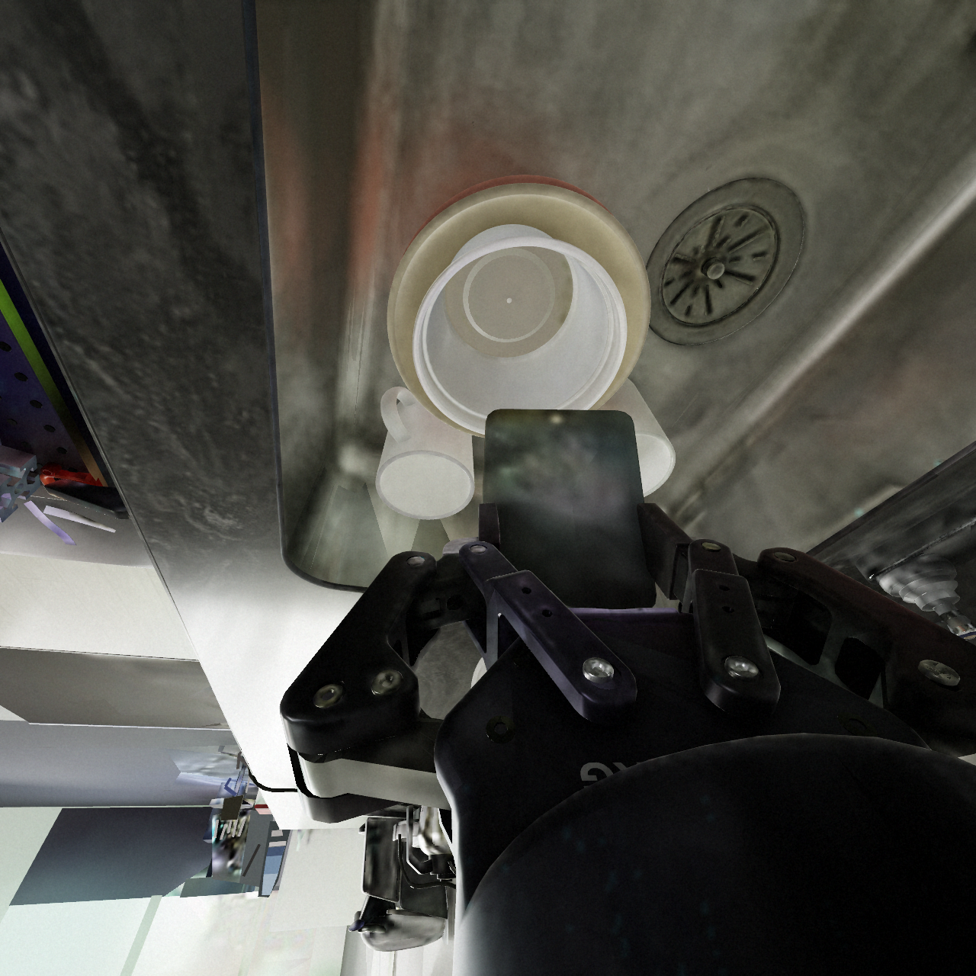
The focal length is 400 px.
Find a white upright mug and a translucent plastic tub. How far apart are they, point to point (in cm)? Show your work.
White upright mug: at (409, 465), depth ≈ 37.7 cm
Translucent plastic tub: at (534, 346), depth ≈ 29.9 cm
Difference in the image plane ≈ 13.8 cm
Depth difference = 37.7 - 29.9 = 7.8 cm
Distance = √(difference in the image plane² + depth difference²) = √(13.8² + 7.8²) = 15.9 cm
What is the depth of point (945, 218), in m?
0.26
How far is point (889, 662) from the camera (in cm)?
8.5
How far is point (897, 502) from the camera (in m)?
0.27
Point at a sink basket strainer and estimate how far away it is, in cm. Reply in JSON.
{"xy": [721, 267], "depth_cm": 30.3}
